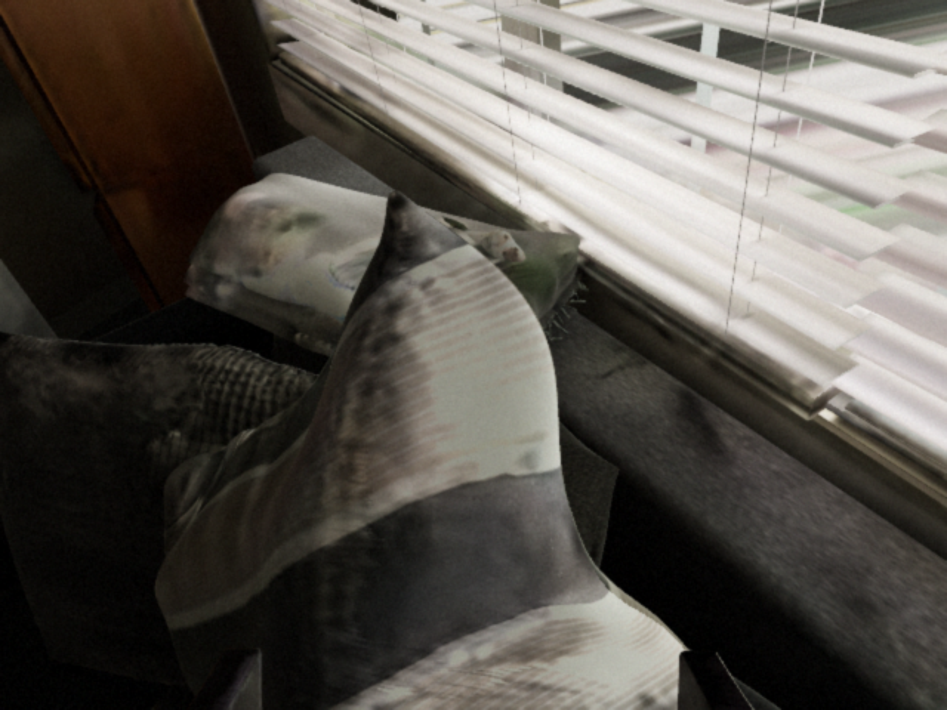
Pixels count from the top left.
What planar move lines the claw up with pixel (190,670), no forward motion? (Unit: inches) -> 7.6 in left; 7.6 in down
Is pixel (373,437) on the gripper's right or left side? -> Left
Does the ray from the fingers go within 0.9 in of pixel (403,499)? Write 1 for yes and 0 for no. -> 0
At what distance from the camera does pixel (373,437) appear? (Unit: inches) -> 12.1 in
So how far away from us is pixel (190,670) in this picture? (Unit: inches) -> 18.5 in
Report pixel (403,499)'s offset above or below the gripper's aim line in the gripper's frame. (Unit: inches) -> 0.8 in down
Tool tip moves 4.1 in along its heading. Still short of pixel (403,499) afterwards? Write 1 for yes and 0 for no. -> 1
